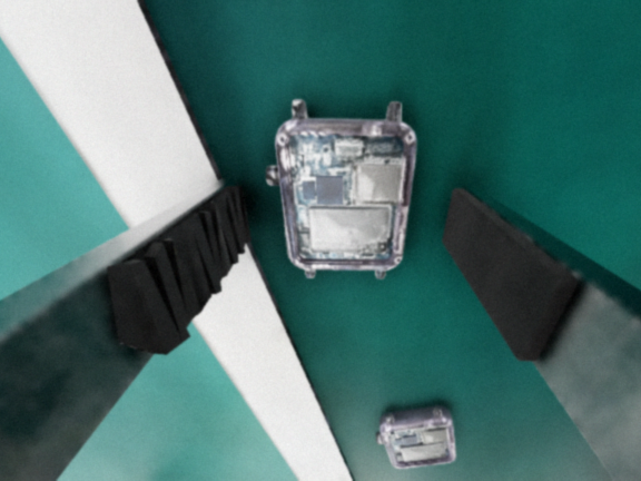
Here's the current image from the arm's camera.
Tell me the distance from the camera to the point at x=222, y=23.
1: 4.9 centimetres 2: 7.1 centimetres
2
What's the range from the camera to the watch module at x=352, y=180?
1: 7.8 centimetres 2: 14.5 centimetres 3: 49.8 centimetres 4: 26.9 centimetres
1
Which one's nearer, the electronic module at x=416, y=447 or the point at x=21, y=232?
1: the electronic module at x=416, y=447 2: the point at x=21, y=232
2
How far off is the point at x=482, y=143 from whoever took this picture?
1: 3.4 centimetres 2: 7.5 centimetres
2
